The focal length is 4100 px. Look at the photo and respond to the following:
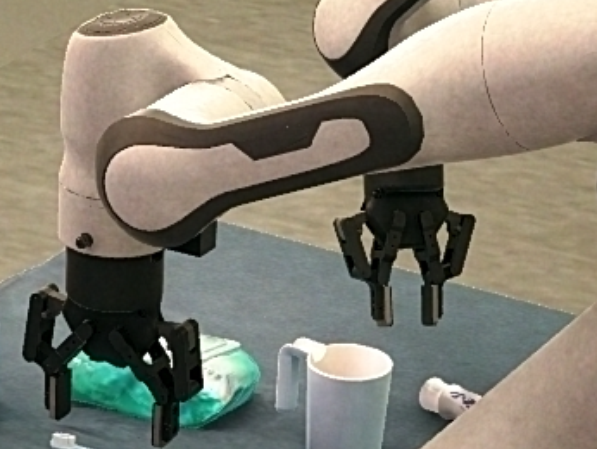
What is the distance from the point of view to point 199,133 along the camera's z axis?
291.8 cm

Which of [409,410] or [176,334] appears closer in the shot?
[176,334]

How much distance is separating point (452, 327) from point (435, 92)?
1260 millimetres

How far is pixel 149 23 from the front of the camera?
3031 mm

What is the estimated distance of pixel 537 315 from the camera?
13.627ft

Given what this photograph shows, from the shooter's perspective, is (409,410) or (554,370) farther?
(409,410)

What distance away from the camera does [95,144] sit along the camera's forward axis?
3.044m

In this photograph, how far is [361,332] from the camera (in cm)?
408.9

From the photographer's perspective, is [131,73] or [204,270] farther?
[204,270]

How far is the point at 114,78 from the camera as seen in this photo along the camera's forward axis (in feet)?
9.923

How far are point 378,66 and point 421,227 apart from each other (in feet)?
2.938

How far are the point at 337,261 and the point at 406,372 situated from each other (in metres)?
0.273

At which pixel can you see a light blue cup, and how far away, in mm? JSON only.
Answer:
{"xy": [354, 375], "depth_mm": 3819}

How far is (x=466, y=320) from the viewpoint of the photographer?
162.66 inches

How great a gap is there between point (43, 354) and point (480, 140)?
46.6 centimetres

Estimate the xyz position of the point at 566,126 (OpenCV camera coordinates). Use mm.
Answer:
(187, -68, 2857)

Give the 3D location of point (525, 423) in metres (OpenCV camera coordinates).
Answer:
(0.162, 0.142, 2.924)

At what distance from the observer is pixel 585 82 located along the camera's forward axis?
282.8 centimetres
